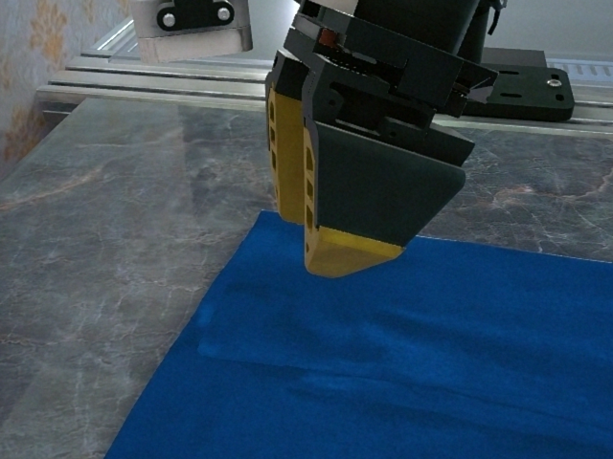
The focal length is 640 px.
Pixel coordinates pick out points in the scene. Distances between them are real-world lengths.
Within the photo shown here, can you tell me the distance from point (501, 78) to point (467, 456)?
1.114 feet

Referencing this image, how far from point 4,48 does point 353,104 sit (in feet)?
1.209

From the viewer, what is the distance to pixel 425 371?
279 mm

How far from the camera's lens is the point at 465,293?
317 mm

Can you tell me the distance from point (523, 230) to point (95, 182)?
26.6cm

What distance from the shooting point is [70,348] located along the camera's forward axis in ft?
0.990

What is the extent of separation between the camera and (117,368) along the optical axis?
0.957 feet

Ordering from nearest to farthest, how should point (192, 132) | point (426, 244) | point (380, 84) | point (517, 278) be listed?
point (380, 84) → point (517, 278) → point (426, 244) → point (192, 132)

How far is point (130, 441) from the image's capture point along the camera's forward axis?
10.02 inches

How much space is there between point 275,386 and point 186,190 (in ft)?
0.562

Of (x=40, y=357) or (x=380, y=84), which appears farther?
(x=40, y=357)

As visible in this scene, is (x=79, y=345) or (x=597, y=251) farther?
(x=597, y=251)

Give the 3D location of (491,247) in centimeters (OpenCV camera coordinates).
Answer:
(9.8, 0.9, 34.2)

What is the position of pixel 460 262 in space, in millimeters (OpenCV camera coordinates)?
(80, 17, 334)

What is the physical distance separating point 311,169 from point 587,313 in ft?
0.517

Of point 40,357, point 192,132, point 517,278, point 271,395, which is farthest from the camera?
point 192,132

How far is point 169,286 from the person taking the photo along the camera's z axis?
1.099 feet

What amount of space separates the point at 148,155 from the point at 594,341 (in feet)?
0.980

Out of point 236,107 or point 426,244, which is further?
point 236,107

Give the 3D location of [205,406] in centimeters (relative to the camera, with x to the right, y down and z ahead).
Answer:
(-4.2, 7.4, 26.7)

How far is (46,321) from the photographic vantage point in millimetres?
316

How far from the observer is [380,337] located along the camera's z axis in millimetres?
295

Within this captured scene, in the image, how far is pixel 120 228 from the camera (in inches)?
14.79
